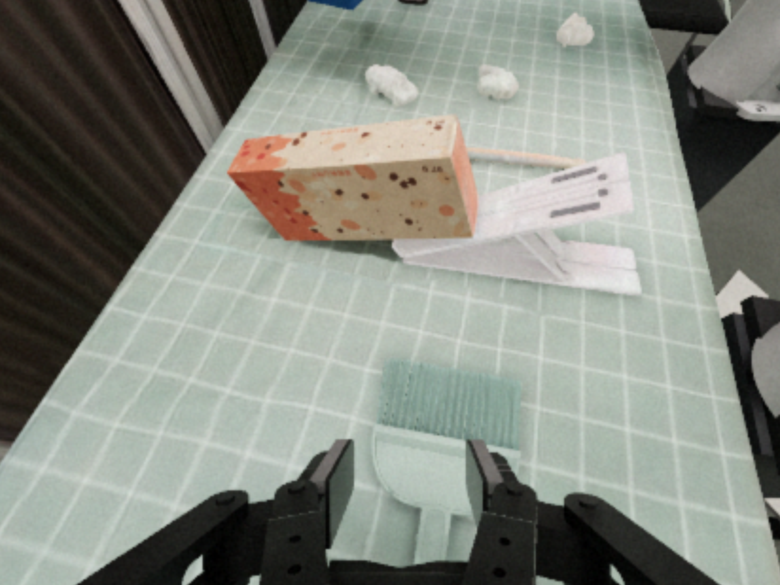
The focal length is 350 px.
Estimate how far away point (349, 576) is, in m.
0.072
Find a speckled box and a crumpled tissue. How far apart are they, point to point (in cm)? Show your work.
Speckled box: at (300, 194), depth ≈ 32.0 cm
Crumpled tissue: at (406, 91), depth ≈ 49.8 cm
Gap across the image ≈ 22.6 cm
Depth gap = 49.8 - 32.0 = 17.8 cm
Straight-line distance = √(gap across the image² + depth gap²) = √(22.6² + 17.8²) = 28.8 cm
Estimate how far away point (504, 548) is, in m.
0.072
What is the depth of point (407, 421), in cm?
29.5
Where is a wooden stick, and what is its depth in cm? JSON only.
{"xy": [549, 161], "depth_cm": 44.3}
